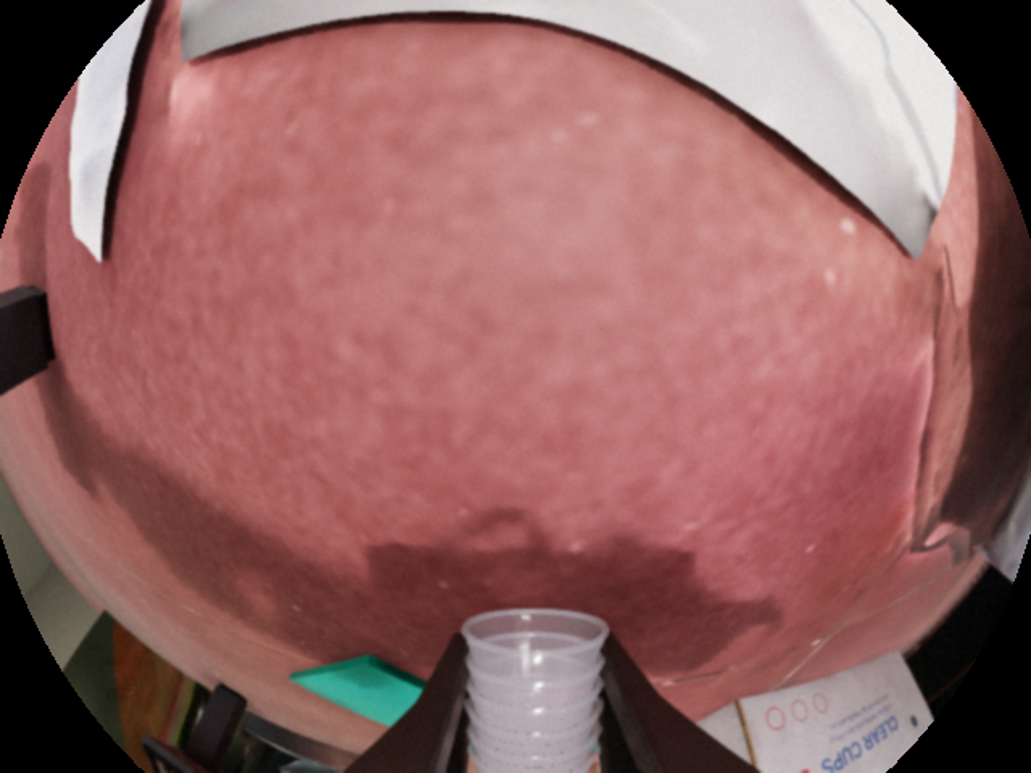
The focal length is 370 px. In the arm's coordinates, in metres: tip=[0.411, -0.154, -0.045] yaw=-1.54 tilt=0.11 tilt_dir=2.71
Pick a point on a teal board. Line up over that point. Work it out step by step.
Teal board: pixel (392, 699)
Spot straight below the gripper: (533, 628)
Error right in the image ~ -0.080 m
Error up in the image ~ -0.121 m
Image right, in the arm's axes = (cos(yaw), sin(yaw)) = (cos(-1.54), sin(-1.54)) = (0.031, -1.000)
Image up, in the arm's axes = (-sin(yaw), cos(yaw)) = (1.000, 0.031)
Move = error right * image right + error up * image up = -0.080 * (0.031, -1.000) + (-0.121) * (1.000, 0.031) = (-0.123, 0.076) m
Target = tip + move = (0.411, -0.154) + (-0.123, 0.076) = (0.288, -0.078) m
Length of the move = sqrt((-0.123)**2 + 0.076**2) = 0.145 m
Already lined up (within 0.02 m)? 0.145 >= 0.02, so no
